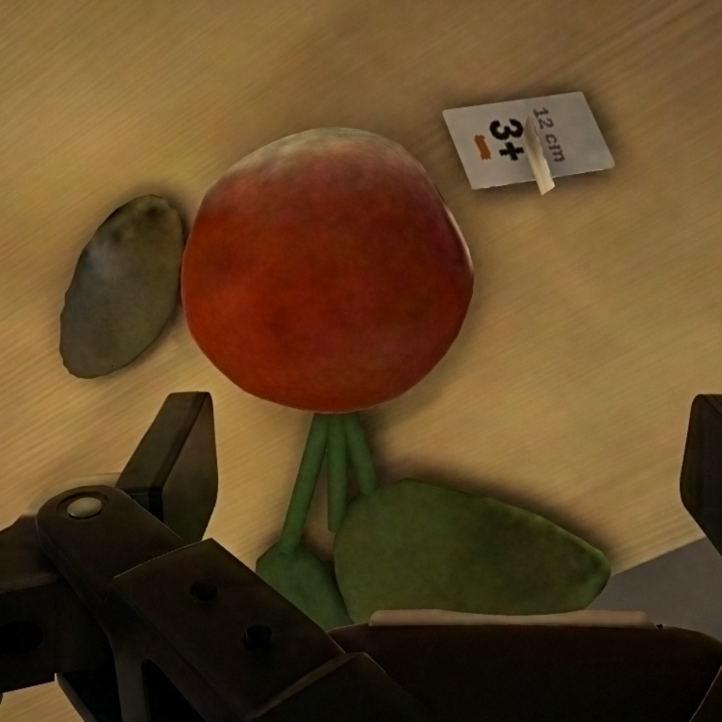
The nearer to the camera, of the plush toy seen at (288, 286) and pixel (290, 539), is the plush toy seen at (288, 286).
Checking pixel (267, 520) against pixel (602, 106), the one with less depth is pixel (602, 106).
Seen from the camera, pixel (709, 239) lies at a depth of 0.238 m.
